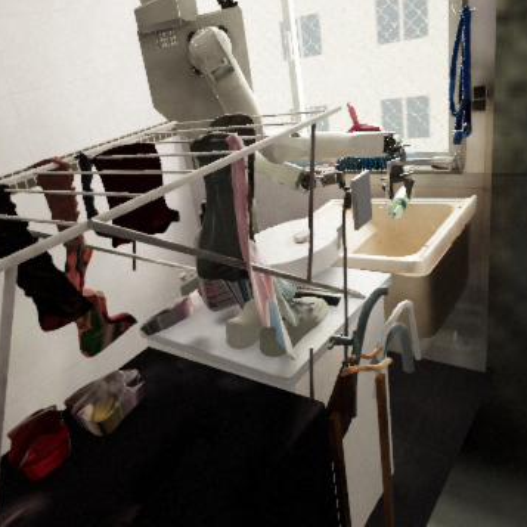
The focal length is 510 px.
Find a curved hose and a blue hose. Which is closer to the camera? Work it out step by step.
Curved hose: pixel (393, 331), depth: about 148.9 cm
Blue hose: pixel (462, 112), depth: about 175.5 cm
Depths: 148.9 < 175.5
Closer to the camera: curved hose
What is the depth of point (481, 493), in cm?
262.0
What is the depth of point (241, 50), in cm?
183.2
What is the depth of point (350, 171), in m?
2.295
